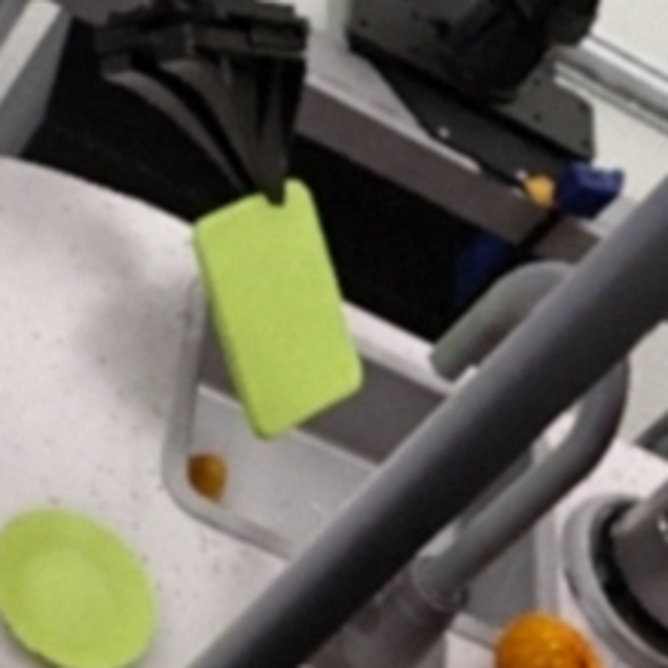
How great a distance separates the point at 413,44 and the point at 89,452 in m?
0.456

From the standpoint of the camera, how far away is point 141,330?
110.4cm

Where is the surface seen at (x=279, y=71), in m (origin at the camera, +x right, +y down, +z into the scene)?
(-0.029, -0.139, 1.080)

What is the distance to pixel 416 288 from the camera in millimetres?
1482

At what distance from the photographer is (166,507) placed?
1.034 meters

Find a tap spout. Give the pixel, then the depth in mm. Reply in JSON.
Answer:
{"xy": [562, 477], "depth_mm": 926}

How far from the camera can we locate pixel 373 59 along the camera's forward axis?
1.353 m

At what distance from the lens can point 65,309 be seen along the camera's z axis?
1.081 metres

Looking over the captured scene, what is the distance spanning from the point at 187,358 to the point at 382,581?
334 millimetres

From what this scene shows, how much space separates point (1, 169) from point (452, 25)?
0.386 metres

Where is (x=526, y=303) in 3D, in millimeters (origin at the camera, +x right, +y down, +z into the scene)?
(90, -14, 967)

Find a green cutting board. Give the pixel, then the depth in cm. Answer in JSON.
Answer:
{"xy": [245, 282], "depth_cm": 105.0}

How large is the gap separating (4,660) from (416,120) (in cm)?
54.8

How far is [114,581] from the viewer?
0.979 meters

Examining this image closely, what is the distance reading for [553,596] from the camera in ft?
3.767

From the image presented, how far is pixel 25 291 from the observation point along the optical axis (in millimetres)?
1073
